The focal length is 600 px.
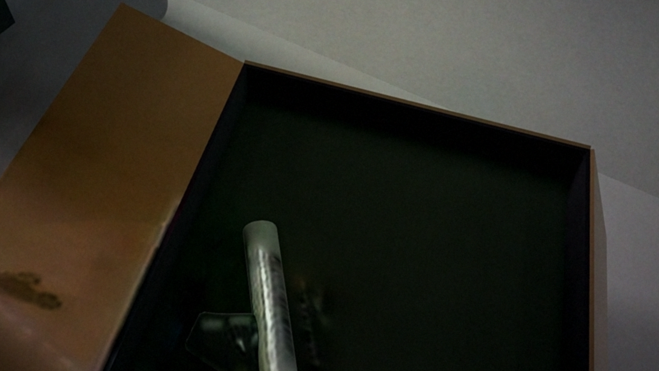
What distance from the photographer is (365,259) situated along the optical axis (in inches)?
24.54

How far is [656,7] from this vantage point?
1.38 meters

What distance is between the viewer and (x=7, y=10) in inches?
29.31

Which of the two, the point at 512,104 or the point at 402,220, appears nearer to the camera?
the point at 402,220

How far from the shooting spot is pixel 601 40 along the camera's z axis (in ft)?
4.28

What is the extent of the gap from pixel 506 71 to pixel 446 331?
2.569 feet

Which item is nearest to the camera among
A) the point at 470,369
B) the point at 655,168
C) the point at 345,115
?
the point at 470,369

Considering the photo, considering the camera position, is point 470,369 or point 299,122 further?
point 299,122

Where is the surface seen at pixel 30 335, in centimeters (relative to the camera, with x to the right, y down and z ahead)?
(-24.7, 12.4, 49.8)

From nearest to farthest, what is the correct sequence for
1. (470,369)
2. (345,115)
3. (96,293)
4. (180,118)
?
(96,293) < (470,369) < (180,118) < (345,115)

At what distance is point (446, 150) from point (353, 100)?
0.13 metres

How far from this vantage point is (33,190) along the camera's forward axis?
0.57m

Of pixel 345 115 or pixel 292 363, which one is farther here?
pixel 345 115

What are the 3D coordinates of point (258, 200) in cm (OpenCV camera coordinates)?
(-7.7, 1.6, 65.0)

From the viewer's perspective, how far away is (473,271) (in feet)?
2.06

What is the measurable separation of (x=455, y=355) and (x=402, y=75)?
728mm

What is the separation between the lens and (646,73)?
126.3cm

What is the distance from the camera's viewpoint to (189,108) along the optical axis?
644mm

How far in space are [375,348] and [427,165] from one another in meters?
0.23

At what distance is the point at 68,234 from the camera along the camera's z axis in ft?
1.80

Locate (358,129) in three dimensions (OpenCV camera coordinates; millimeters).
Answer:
(35, -66, 715)

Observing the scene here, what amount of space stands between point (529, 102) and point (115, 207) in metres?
0.88

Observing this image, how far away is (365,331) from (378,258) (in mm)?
80
